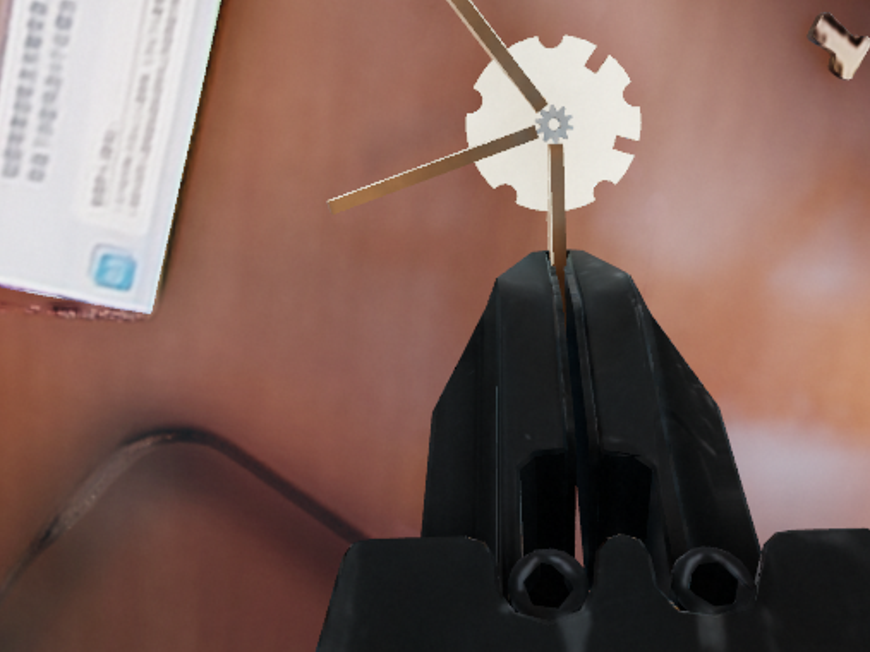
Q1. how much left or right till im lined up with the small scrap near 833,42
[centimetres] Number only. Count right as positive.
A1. +5.2

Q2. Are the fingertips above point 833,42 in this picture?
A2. no

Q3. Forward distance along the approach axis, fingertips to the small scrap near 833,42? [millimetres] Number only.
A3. 34

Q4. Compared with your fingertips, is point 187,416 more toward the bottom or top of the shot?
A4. bottom

